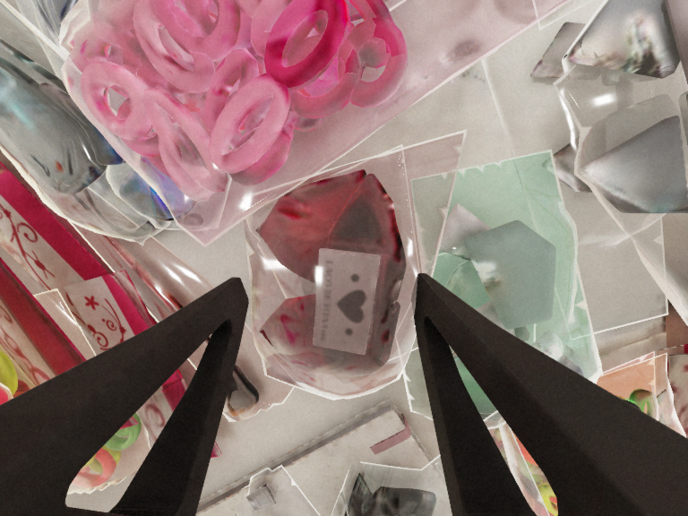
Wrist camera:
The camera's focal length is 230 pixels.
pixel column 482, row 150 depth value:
13 centimeters
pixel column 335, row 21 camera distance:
6 centimeters
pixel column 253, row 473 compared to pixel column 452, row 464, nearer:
pixel column 452, row 464
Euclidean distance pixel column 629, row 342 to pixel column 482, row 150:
16 centimeters
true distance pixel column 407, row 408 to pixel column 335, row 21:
19 centimeters
